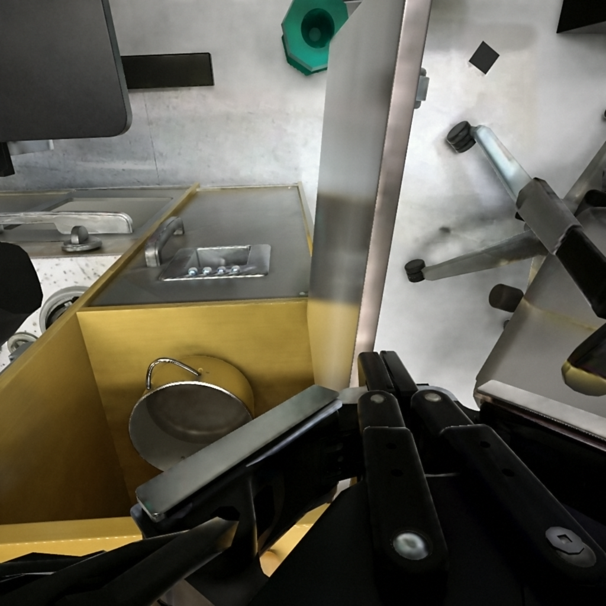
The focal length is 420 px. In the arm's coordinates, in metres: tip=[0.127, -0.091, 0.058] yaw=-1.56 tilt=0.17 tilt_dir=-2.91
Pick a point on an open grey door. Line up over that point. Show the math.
Open grey door: pixel (377, 58)
Going straight down, the gripper lands at: (370, 351)
Error right in the picture ≈ 0.003 m
Error up in the picture ≈ 0.114 m
Picture right, in the arm's axes = (cos(yaw), sin(yaw)) = (cos(-1.56), sin(-1.56)) = (0.011, -1.000)
Picture up, in the arm's axes = (-sin(yaw), cos(yaw)) = (1.000, 0.011)
Move = error right × picture right + error up × picture up = 0.003 × (0.011, -1.000) + 0.114 × (1.000, 0.011) = (0.114, -0.002) m
Target = tip + move = (0.127, -0.091) + (0.114, -0.002) = (0.241, -0.093) m
Distance to move = √(0.114² + (-0.002)²) = 0.114 m
Already lined up (within 0.02 m)? 0.114 ≥ 0.02, so no
